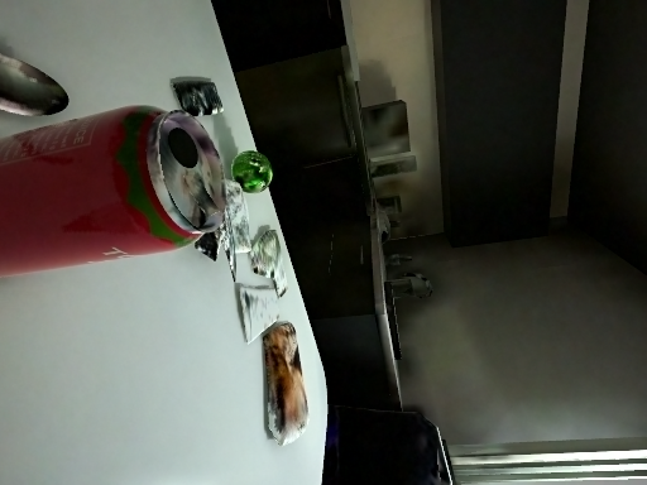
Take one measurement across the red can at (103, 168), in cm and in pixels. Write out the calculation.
Actual size ≈ 6.0 cm
Opposite edges: (95, 113), (117, 258)
Apparent size = √((117 − 95)² + (258 − 113)²) = 147 px
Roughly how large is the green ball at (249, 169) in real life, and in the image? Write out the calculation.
Actual size ≈ 5.8 cm
Opposite edges: (236, 156), (266, 186)
Apparent size = √((266 − 236)² + (186 − 156)²) = 42 px
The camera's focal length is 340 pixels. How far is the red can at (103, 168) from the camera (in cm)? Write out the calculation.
Distance from the camera = focal length × actual size ÷ apparent size = 340 × 6.0 ÷ 147 = 13.9 cm
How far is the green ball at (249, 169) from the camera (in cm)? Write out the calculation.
Distance from the camera = focal length × actual size ÷ apparent size = 340 × 5.8 ÷ 42 = 47.0 cm
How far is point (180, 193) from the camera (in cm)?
14.6
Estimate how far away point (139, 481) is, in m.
0.250
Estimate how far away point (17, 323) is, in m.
0.185
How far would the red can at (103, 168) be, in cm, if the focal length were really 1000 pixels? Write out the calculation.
Distance from the camera = focal length × actual size ÷ apparent size = 1000 × 6.0 ÷ 147 = 40.8 cm
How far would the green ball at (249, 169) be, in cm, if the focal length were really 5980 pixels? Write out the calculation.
Distance from the camera = focal length × actual size ÷ apparent size = 5980 × 5.8 ÷ 42 = 825.8 cm
